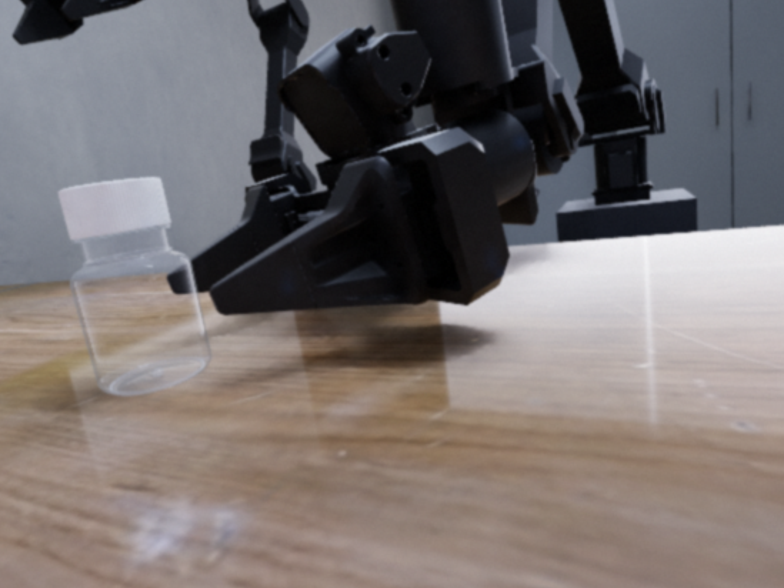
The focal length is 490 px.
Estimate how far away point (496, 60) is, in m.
0.26
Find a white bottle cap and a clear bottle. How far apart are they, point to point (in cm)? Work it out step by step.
White bottle cap: at (137, 200), depth ≈ 18.3 cm
Clear bottle: at (166, 323), depth ≈ 18.7 cm
Difference in the image plane ≈ 4.7 cm
Depth difference = 18.7 - 18.3 = 0.4 cm
Distance = √(difference in the image plane² + depth difference²) = √(4.7² + 0.4²) = 4.7 cm
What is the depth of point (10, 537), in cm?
11.2
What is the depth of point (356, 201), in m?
0.18
